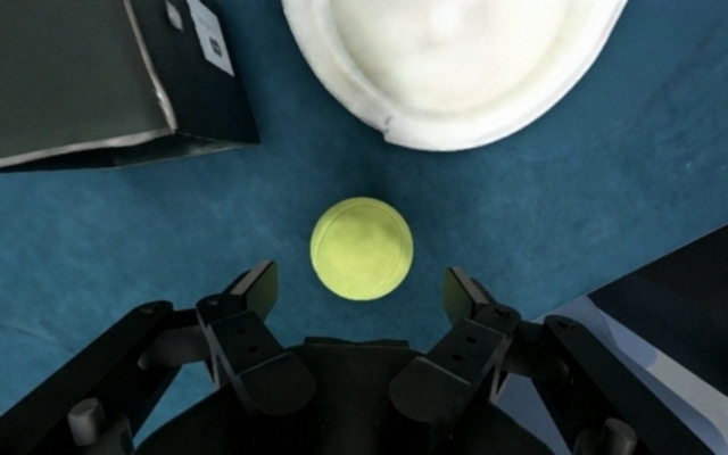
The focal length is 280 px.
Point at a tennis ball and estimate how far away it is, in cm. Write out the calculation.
Location: (366, 263)
Edge pixels: (361, 197), (361, 300)
Size in pixels = 300 - 197 = 103 px
Actual size ≈ 6.1 cm
Depth = focal length × actual size / size in pixels = 280 × 6.1 / 103 = 16.6 cm
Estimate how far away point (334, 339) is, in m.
0.085
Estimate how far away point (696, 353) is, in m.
0.344
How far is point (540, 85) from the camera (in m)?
0.179
